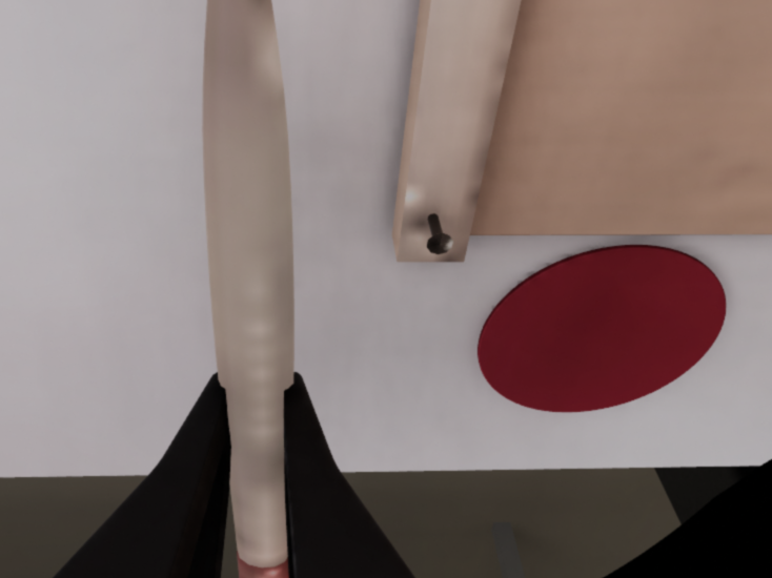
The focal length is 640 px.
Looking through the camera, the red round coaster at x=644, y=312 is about 23.5 centimetres away.
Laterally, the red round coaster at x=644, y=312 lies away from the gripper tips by 13.6 centimetres right.
